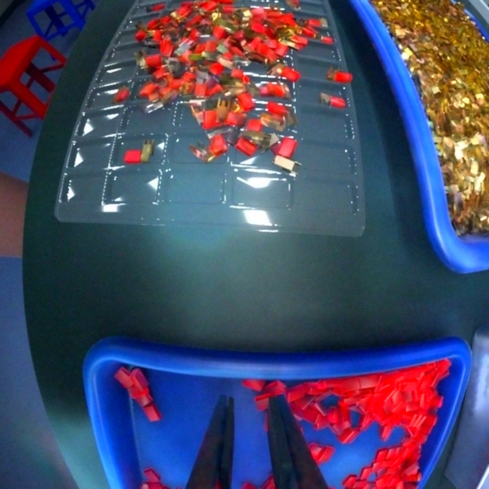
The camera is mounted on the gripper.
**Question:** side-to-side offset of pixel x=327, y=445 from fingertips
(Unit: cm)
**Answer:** Right 5.1 cm.

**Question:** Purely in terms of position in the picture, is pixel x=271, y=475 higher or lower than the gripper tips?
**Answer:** Lower.

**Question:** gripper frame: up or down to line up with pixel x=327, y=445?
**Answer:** Down.

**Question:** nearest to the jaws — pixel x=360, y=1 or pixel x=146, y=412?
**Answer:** Pixel x=146, y=412.

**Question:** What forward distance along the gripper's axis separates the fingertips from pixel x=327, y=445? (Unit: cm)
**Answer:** 3.3 cm.

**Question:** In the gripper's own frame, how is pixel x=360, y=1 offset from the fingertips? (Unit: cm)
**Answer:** Right 9.5 cm, up 28.2 cm, forward 0.6 cm.

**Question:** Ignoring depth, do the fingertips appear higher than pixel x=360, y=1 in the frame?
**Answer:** No.

